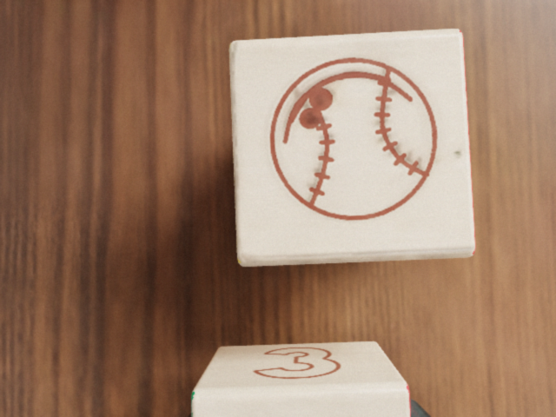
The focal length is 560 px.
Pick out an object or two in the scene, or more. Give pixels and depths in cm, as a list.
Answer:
- white block (309,171): 7.1 cm

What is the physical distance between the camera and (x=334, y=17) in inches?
5.21

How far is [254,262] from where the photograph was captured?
0.07 m

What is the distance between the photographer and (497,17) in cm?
13.1

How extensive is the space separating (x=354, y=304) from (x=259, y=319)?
0.02m

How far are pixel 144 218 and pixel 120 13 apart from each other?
50 millimetres

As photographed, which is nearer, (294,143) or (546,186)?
(294,143)

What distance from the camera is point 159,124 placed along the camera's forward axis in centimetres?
13.3

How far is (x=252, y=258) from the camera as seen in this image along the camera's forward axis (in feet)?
0.23

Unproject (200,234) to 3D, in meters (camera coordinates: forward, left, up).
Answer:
(0.131, 0.018, -0.006)

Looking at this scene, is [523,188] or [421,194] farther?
[523,188]

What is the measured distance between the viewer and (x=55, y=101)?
5.27 inches

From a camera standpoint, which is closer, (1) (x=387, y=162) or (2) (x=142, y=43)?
(1) (x=387, y=162)

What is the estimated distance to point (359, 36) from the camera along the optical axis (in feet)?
0.23

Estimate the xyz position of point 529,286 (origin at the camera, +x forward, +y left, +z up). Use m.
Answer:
(0.128, -0.058, -0.018)

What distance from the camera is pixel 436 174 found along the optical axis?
0.07 metres

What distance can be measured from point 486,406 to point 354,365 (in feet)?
0.19

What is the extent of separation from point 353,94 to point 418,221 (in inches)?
0.71
